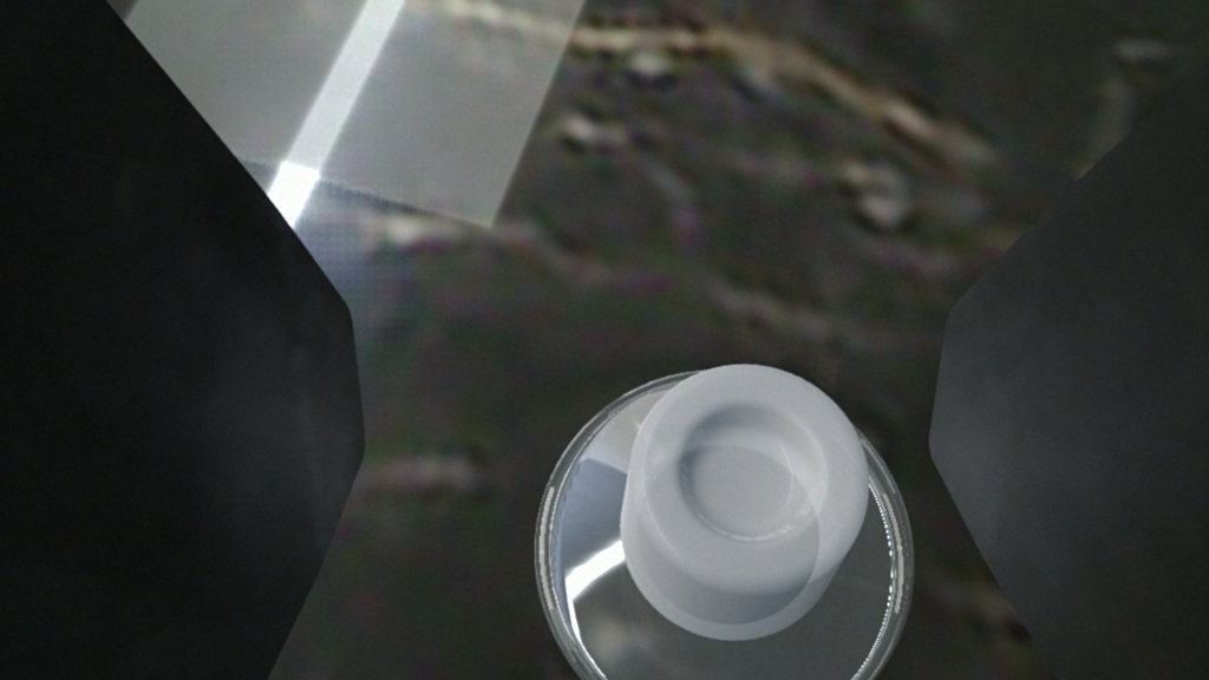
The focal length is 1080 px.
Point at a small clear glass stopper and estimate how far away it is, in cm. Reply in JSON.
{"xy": [690, 548], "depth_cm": 8.2}
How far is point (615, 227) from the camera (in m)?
0.129
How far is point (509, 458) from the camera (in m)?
0.118
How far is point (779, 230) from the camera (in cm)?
12.9
